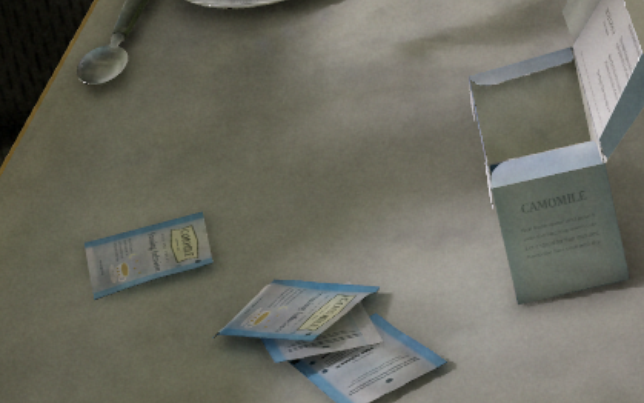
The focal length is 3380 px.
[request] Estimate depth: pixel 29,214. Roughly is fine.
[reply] 2.2 m.
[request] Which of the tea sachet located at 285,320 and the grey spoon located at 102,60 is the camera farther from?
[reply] The grey spoon.
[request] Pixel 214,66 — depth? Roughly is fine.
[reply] 2.3 m.
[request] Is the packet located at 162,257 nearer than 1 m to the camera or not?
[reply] No.
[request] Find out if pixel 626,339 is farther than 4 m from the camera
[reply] No.
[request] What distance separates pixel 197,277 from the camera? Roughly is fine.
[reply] 2.0 m.
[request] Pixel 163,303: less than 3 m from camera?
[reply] Yes.
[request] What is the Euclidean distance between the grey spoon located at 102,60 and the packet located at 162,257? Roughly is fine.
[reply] 0.3 m.
